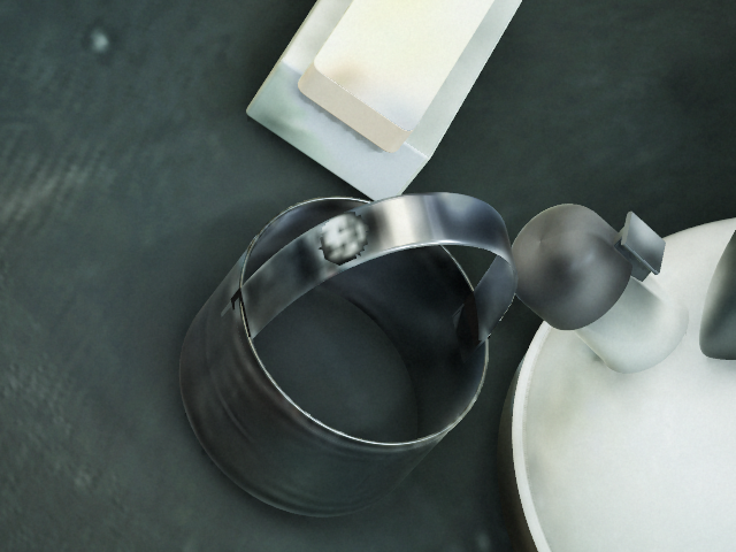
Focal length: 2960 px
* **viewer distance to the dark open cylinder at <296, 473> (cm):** 58.9
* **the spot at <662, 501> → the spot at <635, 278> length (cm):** 4.5
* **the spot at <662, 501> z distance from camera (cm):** 58.8
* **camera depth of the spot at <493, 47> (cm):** 66.0
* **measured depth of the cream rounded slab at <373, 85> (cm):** 62.5
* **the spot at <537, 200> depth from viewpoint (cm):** 67.3
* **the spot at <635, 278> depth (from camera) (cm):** 59.1
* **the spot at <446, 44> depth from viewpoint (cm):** 64.0
